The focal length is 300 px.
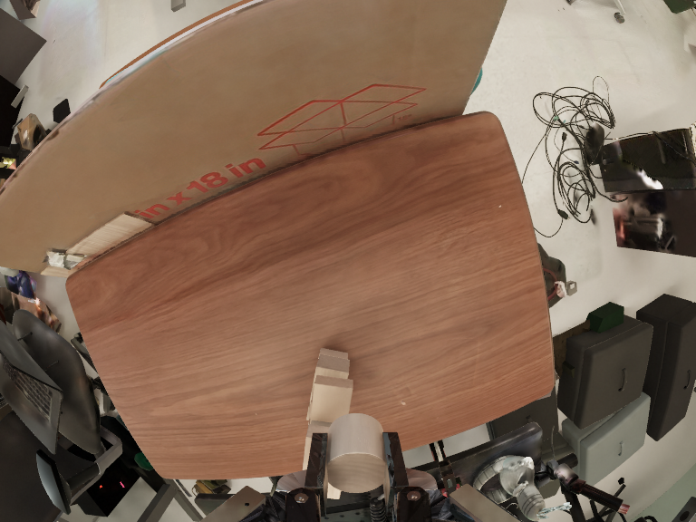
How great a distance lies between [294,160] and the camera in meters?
0.302

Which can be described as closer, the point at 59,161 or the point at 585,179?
the point at 59,161

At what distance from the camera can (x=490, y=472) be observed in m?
0.332

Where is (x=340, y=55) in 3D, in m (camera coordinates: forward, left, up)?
(0.173, 0.005, 0.139)

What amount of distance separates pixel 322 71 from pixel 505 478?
52.0cm

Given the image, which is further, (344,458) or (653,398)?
(653,398)

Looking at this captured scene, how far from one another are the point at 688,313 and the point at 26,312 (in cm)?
264.4

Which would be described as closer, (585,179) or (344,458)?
(344,458)

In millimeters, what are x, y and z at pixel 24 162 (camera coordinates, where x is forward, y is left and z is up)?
(126, 245, 74)

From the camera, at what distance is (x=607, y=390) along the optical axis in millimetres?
843

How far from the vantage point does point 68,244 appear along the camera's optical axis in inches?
10.41

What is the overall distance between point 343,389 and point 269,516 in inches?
5.21

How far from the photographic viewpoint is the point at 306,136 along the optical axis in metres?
0.264

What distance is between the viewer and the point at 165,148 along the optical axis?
0.666ft

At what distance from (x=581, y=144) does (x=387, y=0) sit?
4.187ft

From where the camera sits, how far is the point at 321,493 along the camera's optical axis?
91mm

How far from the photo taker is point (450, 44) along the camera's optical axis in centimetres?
17.9
